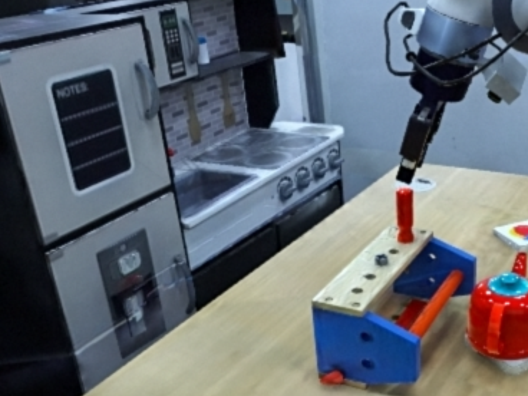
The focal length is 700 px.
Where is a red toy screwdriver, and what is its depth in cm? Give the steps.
Location: (401, 195)
Edges: (404, 188), (405, 243)
Size in pixels = √((405 − 404)² + (243 − 188)²) = 55 px
True size ≈ 8.2 cm
Depth = focal length × true size / size in pixels = 700 × 8.2 / 55 = 104.4 cm
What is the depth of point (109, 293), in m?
1.17
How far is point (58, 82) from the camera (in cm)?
102.1
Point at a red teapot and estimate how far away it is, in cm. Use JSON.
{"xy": [507, 319], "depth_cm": 90.2}
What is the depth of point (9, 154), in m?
0.99
